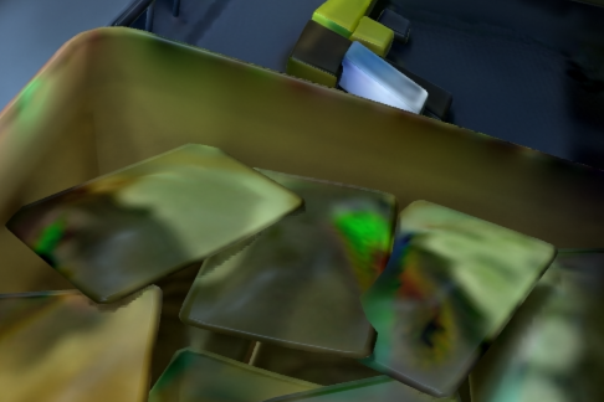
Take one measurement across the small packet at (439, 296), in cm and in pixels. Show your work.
True size ≈ 3.5 cm
Endpoints: (384, 270), (504, 326)
Size in pixels = √((504 − 384)² + (326 − 270)²) = 132 px
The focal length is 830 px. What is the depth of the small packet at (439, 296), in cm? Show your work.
Depth = focal length × true size / size in pixels = 830 × 3.5 / 132 = 22.0 cm
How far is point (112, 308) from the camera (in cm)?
19.2
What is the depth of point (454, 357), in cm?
19.7
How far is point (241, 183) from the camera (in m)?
0.240
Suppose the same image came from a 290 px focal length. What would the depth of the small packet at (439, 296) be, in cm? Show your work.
Depth = focal length × true size / size in pixels = 290 × 3.5 / 132 = 7.7 cm
